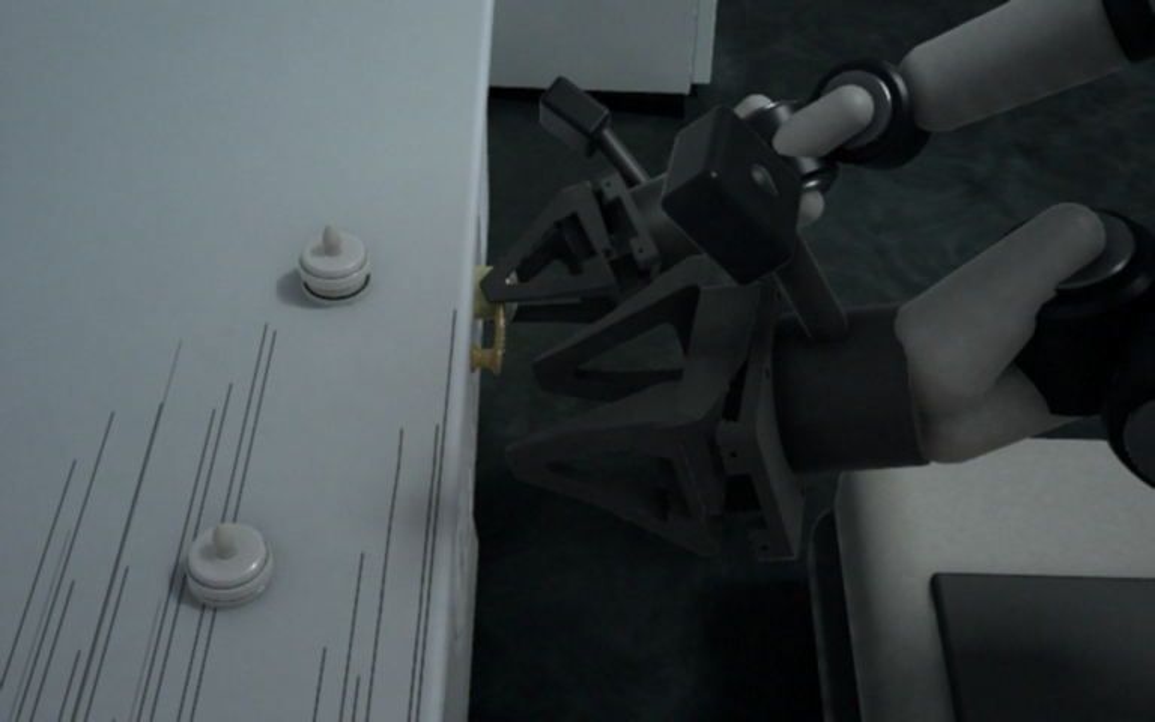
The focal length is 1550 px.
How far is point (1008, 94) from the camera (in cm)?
88.6
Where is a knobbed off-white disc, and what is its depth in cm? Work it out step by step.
Location: (235, 555)
Edges: (185, 562), (272, 562)
Span in the image = 272 - 185 = 87 px
Real span ~ 3.0 cm
Distance = focal length * real span / span in the image = 1550 * 3.0 / 87 = 53.4 cm
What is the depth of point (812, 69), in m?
1.640
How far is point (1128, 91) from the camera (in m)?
1.619
